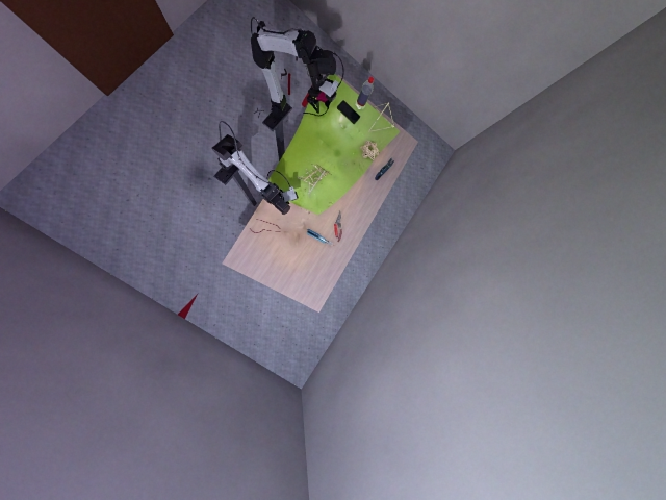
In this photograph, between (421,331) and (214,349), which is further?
(214,349)

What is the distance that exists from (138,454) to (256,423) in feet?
2.088

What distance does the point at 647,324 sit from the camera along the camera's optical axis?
511mm

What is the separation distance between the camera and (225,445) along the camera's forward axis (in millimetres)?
1048

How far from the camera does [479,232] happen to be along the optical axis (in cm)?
123.2

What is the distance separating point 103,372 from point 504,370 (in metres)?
1.759

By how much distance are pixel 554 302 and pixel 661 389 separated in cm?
29.0

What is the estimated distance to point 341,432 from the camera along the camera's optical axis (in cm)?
116.9

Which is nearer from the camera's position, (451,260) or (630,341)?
(630,341)

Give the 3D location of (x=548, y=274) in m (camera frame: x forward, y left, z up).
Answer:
(0.770, -0.823, -0.093)

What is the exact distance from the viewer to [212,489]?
33.61 inches

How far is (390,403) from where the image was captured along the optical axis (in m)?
1.010

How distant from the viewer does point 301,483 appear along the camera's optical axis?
3.671ft

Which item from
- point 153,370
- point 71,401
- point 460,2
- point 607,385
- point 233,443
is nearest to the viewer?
point 607,385

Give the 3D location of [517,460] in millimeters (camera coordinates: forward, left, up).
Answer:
(552, -505, -576)

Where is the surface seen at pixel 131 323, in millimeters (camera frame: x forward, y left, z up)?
(1384, 1380, -503)

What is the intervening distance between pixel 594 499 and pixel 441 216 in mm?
1607

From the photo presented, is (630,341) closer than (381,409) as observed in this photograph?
Yes

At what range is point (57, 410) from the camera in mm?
771

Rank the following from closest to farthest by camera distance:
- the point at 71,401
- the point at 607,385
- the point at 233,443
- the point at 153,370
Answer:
the point at 607,385 → the point at 71,401 → the point at 233,443 → the point at 153,370

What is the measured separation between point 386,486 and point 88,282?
2214 mm

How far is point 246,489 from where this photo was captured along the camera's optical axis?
36.63 inches

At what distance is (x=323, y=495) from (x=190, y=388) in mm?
926
